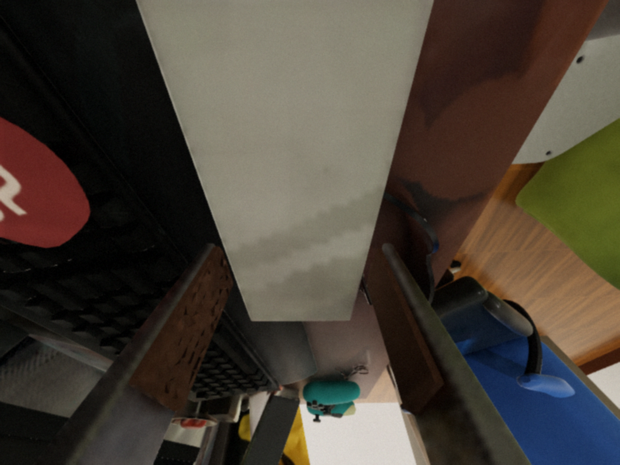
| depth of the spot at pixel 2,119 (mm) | 73 |
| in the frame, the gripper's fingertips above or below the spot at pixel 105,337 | above |
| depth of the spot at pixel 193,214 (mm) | 118 |
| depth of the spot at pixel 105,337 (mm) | 179 |
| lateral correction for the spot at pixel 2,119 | left |
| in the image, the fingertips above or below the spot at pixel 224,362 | above |
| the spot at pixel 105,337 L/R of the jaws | left |
